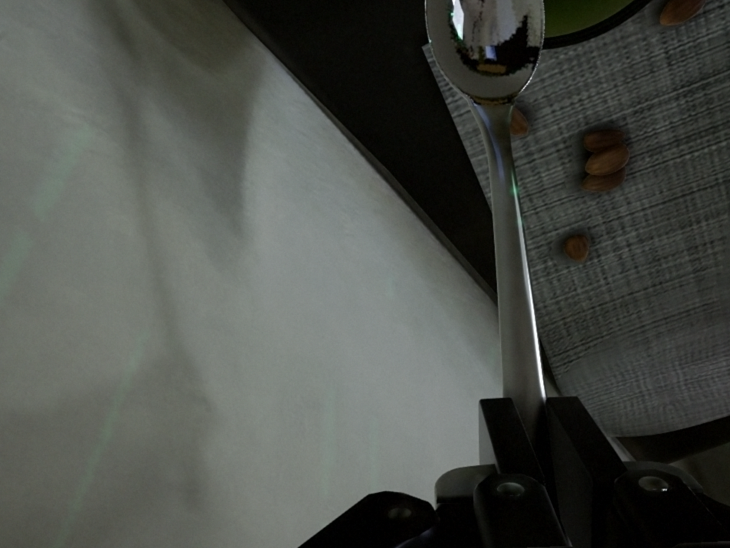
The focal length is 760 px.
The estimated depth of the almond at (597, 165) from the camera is 38.2cm.
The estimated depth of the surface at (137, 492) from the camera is 18.1cm.
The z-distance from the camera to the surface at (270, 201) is 29.7cm.
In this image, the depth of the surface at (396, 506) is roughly 11.8cm.
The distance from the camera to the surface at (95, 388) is 18.4cm.
